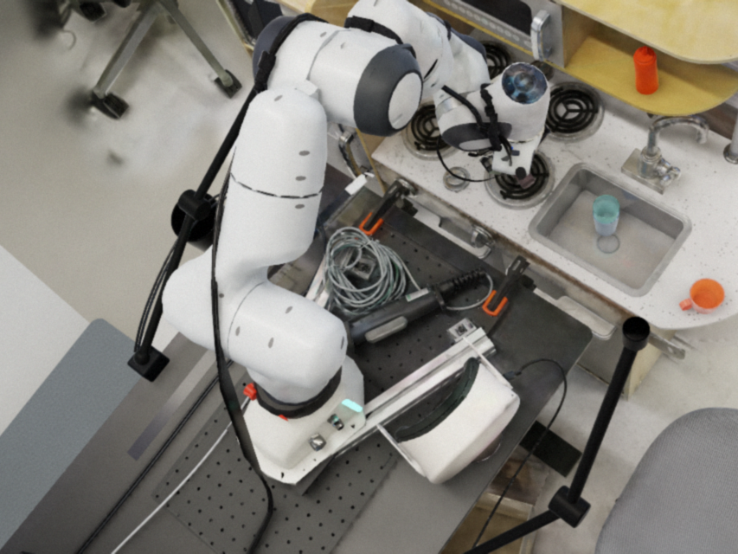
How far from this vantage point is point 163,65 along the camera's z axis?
2818 millimetres

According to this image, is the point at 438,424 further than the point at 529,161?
No

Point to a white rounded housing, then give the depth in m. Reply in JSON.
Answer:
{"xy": [461, 434], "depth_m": 1.319}

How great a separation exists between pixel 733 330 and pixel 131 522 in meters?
1.393

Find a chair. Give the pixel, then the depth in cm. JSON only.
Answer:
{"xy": [129, 38], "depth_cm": 268.2}

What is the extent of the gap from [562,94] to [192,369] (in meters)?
0.874

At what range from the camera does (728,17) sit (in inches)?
52.95

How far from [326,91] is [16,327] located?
1766 mm

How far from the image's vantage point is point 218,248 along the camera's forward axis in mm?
1143

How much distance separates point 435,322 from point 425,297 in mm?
48

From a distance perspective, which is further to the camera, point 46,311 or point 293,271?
point 46,311

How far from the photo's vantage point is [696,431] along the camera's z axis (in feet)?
5.368

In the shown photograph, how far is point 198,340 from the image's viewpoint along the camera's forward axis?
1.199m

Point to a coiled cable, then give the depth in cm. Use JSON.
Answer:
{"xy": [375, 246], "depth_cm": 158.0}

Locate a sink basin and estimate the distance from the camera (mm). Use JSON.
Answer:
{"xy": [610, 260], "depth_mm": 1758}

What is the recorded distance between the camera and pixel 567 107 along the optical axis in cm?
181.1

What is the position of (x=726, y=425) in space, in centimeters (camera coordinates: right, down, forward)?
(62.2, 25.9, 162.4)

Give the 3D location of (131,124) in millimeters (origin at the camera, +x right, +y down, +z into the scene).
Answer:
(-691, -444, 2759)

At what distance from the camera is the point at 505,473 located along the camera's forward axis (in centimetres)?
202.3

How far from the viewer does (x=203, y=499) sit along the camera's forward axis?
5.005ft

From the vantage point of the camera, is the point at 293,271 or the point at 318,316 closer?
the point at 318,316
